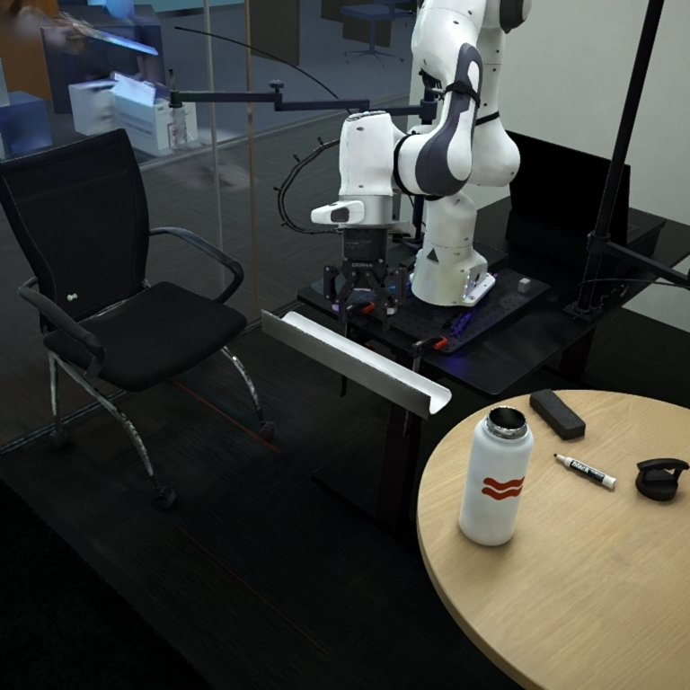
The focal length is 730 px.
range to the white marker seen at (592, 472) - 1.32 meters.
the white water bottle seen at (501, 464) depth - 1.09 meters.
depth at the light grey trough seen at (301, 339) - 1.04 meters.
